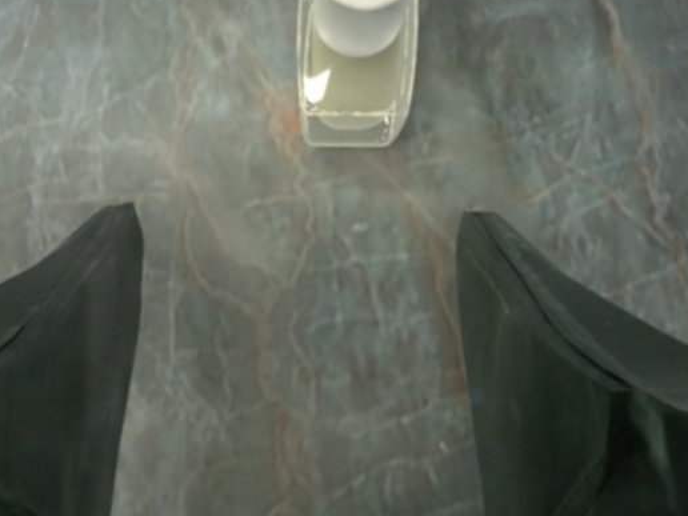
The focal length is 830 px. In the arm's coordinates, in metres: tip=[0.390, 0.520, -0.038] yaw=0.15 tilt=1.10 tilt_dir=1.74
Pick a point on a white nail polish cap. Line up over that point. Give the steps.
White nail polish cap: pixel (362, 8)
Going straight down, the gripper lands at: (306, 212)
Offset right in the picture ≈ 0.009 m
Offset up in the picture ≈ 0.021 m
Picture right, in the arm's axes = (cos(yaw), sin(yaw)) = (cos(0.15), sin(0.15)) = (0.989, 0.149)
Picture up, in the arm's axes = (-sin(yaw), cos(yaw)) = (-0.149, 0.989)
Move = offset right · picture right + offset up · picture up = 0.009 · (0.989, 0.149) + 0.021 · (-0.149, 0.989) = (0.006, 0.022) m
Goal = tip + move = (0.390, 0.520) + (0.006, 0.022) = (0.396, 0.542) m
Distance to move = √(0.006² + 0.022²) = 0.023 m
Lined up before the move (within 0.02 m)? 0.023 ≥ 0.02, so no
